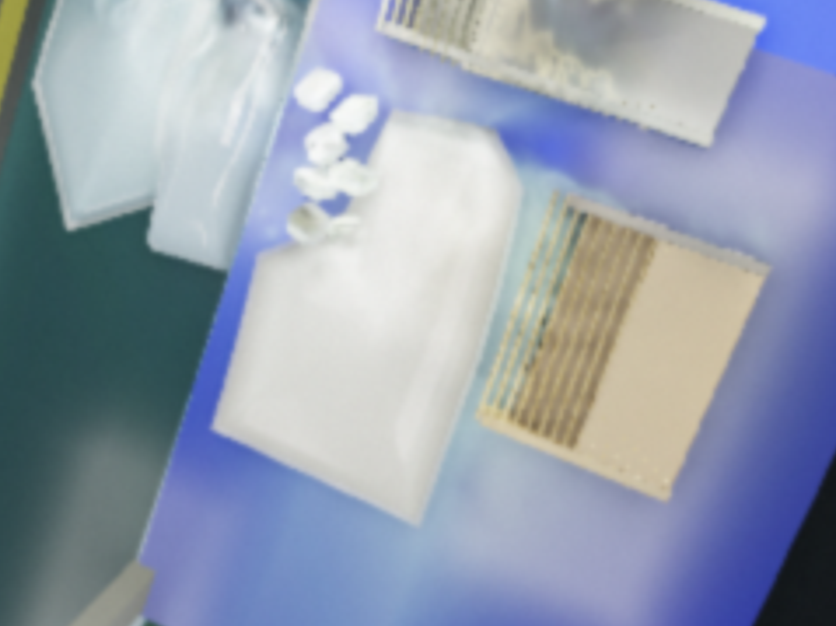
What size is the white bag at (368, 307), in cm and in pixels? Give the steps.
True span ≈ 43.6 cm
Endpoints: (307, 473), (439, 115)
Span in pixels = √((439 - 307)² + (473 - 115)²) = 382 px
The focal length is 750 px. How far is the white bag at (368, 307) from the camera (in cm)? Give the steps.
Distance = focal length × true span / span in pixels = 750 × 43.6 / 382 = 85.6 cm
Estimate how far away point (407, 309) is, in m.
0.801
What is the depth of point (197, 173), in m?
0.850
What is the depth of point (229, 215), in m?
0.870
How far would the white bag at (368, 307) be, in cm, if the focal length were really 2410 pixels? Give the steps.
Distance = focal length × true span / span in pixels = 2410 × 43.6 / 382 = 275.1 cm
